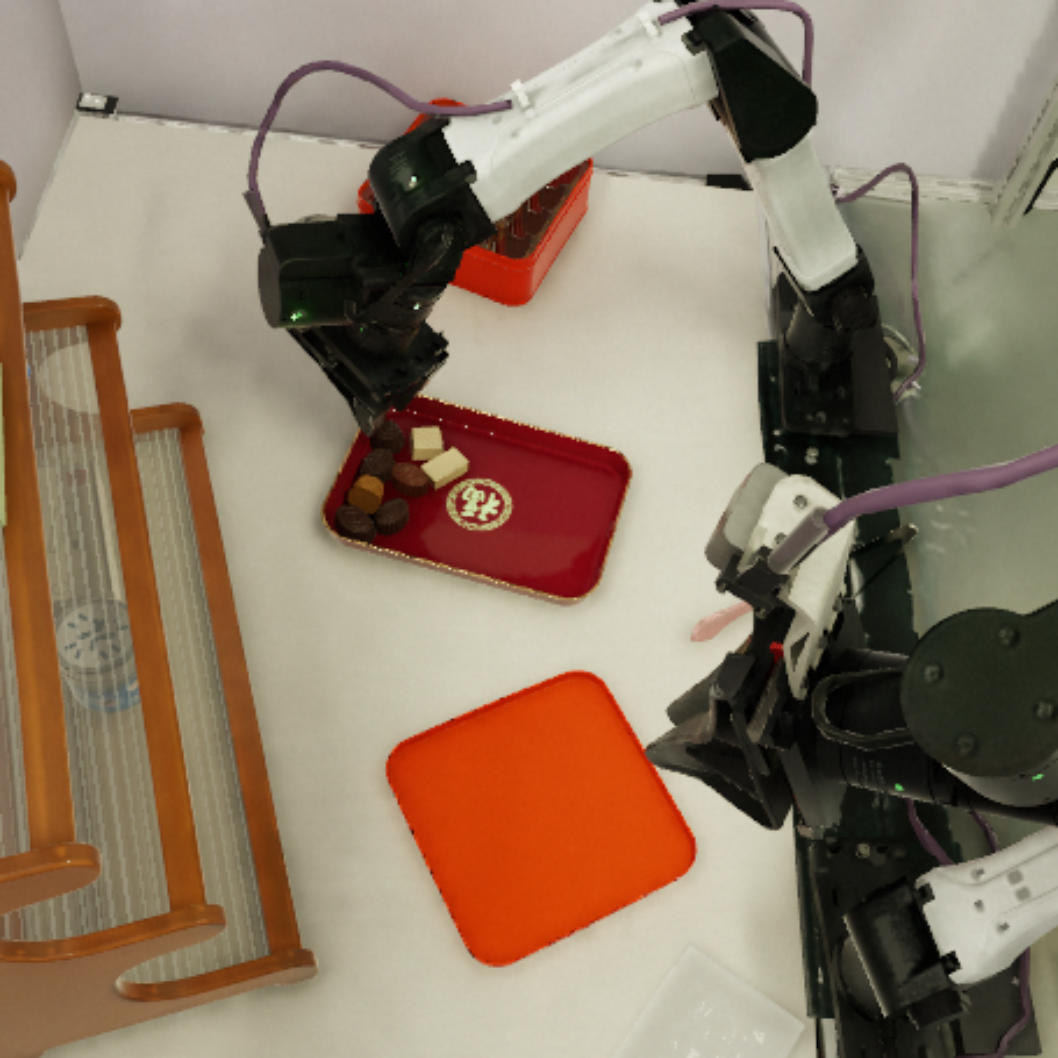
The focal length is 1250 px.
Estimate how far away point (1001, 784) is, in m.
0.403
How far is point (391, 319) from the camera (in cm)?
91.8
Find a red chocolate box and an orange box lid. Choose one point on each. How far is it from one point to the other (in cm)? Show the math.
Red chocolate box: at (501, 273), depth ≈ 119.0 cm
Orange box lid: at (540, 826), depth ≈ 94.0 cm
Offset across the image ≈ 47.7 cm
Depth offset = 119.0 - 94.0 = 25.0 cm
Straight-line distance = √(offset across the image² + depth offset²) = √(47.7² + 25.0²) = 53.9 cm
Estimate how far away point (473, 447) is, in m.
1.119
